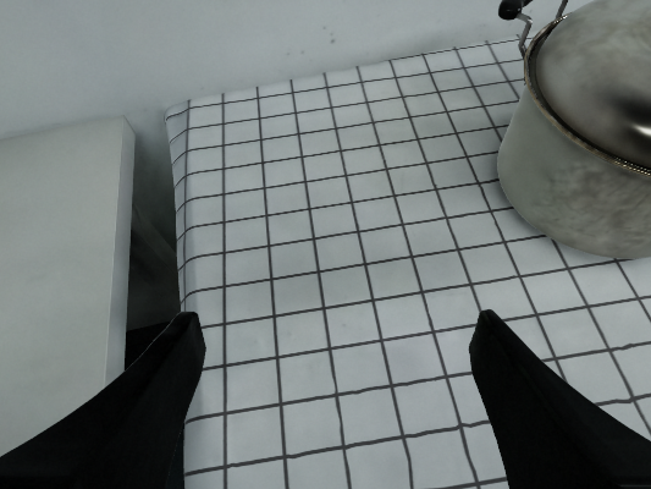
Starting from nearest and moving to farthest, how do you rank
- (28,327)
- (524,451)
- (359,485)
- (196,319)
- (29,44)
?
(524,451)
(196,319)
(359,485)
(28,327)
(29,44)

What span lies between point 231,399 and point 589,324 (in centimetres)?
32.0

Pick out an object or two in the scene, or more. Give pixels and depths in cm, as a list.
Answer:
- silver pot [579, 202]: 33.3 cm

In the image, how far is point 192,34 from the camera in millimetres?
474

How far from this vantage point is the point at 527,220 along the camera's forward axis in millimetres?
396

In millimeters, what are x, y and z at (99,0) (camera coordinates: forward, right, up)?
(425, -239, 259)

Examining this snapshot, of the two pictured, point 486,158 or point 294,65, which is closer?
point 486,158

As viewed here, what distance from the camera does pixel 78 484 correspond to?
8.0 cm

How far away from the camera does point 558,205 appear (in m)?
0.351

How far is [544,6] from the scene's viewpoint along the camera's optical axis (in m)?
0.536

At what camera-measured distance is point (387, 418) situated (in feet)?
1.054

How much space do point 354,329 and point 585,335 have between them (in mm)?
202

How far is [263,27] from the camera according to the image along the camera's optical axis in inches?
19.02

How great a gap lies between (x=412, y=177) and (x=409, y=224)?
0.064m

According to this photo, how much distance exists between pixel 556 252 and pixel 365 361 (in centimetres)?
21.7

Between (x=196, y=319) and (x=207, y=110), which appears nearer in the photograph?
(x=196, y=319)

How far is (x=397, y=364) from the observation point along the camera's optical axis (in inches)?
13.48

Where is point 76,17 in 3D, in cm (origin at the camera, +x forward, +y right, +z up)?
(43.4, -27.0, 24.6)
